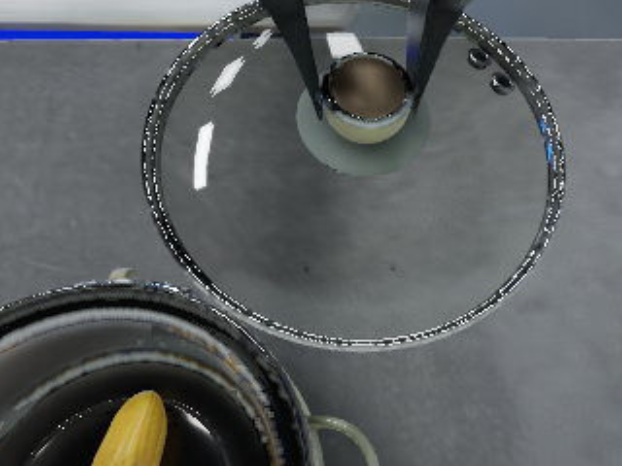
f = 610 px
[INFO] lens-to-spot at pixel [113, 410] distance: 0.441m
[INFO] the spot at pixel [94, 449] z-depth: 0.431m
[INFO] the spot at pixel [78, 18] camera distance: 0.630m
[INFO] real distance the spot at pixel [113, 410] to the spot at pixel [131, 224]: 0.163m
